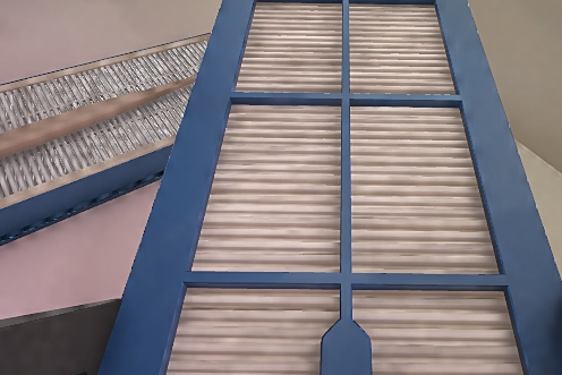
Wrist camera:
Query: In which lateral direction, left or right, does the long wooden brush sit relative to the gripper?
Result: left
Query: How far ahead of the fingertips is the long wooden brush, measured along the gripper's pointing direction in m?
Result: 0.115
